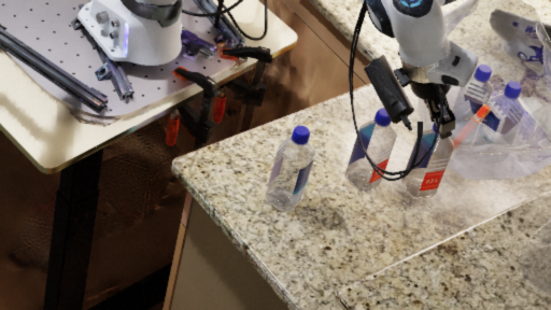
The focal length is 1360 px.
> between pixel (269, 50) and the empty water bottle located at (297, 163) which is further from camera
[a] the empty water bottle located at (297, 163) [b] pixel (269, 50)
b
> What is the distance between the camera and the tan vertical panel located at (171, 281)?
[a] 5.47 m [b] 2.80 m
b
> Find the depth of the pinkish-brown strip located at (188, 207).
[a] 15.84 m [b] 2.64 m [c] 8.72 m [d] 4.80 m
b
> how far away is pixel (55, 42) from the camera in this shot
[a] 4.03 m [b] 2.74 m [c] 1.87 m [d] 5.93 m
b
